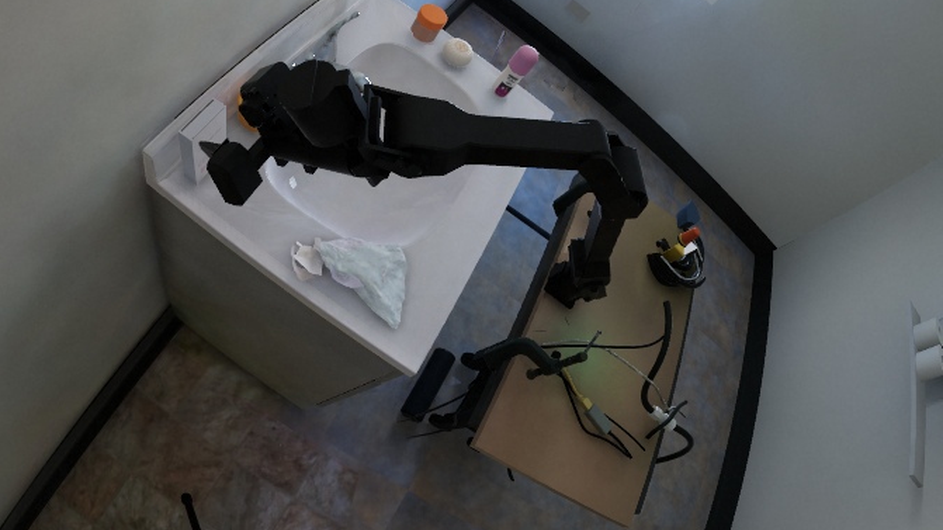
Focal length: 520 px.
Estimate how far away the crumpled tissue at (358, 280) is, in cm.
71.9
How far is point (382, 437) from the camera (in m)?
1.443
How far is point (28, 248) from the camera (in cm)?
48.6
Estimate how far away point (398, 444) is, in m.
1.449
